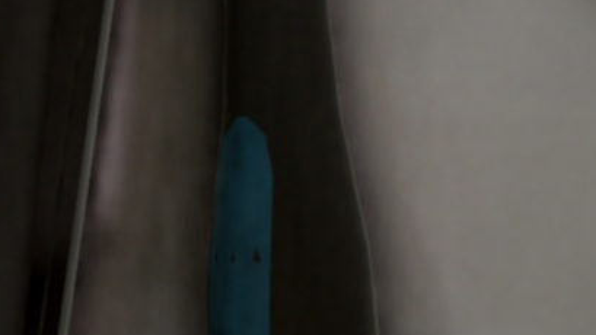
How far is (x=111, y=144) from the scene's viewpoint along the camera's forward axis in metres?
0.106

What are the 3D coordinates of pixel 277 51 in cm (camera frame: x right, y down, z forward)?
(-0.2, -1.1, 9.2)

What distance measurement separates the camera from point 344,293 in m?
0.091

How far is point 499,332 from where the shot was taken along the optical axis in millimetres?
106

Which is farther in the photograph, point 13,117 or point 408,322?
point 408,322

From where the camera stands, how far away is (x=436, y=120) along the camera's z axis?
0.343ft

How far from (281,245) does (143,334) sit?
0.087ft

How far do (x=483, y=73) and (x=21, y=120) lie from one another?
0.050 metres

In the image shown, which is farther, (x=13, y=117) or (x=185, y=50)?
(x=185, y=50)

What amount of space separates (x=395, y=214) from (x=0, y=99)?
46 mm

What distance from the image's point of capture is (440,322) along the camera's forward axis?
10.6 cm

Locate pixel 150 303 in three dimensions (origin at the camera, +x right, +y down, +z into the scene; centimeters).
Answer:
(-1.7, 1.5, 10.7)

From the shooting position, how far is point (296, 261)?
89 mm

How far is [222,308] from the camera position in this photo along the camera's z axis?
92mm

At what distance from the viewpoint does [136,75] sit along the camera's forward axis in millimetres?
106

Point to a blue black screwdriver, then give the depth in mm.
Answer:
[296,203], 90 mm

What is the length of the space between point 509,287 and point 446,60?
0.087 feet
